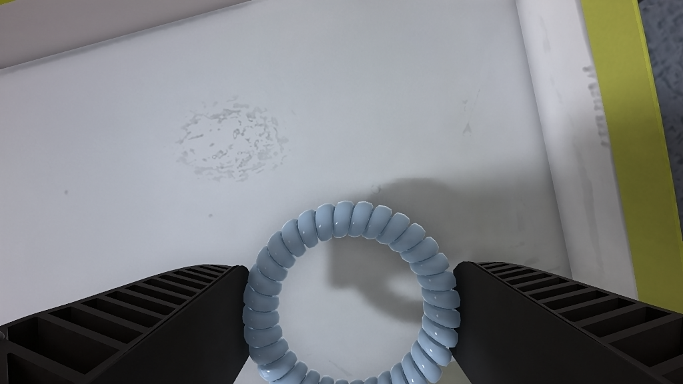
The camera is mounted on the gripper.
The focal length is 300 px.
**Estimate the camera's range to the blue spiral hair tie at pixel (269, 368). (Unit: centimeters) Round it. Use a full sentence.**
From the viewpoint of this photo, the blue spiral hair tie at pixel (269, 368) is 7 centimeters away.

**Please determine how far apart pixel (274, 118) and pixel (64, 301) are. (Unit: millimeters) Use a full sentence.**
The distance from pixel (274, 118) to pixel (64, 301) is 108 millimeters.

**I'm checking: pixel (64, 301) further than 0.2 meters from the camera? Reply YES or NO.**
NO.

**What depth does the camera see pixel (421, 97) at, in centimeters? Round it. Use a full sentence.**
Pixel (421, 97) sits 11 centimeters from the camera.

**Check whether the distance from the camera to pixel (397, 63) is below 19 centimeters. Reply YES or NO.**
YES.

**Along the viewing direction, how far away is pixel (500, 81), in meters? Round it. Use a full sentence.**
Pixel (500, 81) sits 0.11 meters from the camera.

